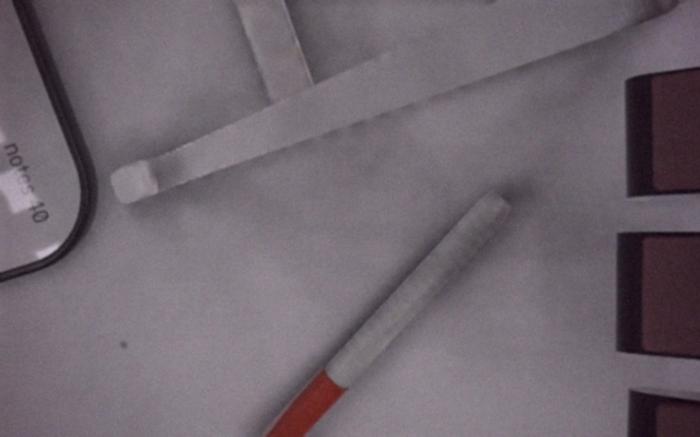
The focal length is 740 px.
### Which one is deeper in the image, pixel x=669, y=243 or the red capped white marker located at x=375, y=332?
the red capped white marker located at x=375, y=332

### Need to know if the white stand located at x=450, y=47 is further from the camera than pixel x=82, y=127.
no

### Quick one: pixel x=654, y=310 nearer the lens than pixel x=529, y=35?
no

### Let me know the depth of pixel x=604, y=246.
around 0.239 meters

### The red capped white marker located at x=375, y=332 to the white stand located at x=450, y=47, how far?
around 0.137 meters

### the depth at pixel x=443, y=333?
around 0.249 meters

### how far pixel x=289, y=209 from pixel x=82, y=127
around 0.075 meters

